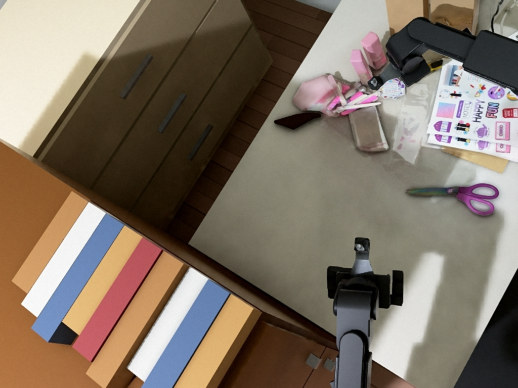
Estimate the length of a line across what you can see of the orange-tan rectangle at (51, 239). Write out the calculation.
Actual size ~ 19.4 cm
Opposite edges: (13, 282), (88, 200)
Size in the image = sqrt((88 - 13)**2 + (282 - 200)**2) = 111 px
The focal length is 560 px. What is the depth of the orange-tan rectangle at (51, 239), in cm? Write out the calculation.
Depth = focal length * actual size / size in the image = 560 * 19.4 / 111 = 97.9 cm
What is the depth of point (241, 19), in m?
2.060
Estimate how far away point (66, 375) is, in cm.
96.2
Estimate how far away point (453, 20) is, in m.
1.317
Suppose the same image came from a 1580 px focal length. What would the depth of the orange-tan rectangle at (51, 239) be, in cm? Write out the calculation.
Depth = focal length * actual size / size in the image = 1580 * 19.4 / 111 = 276.1 cm
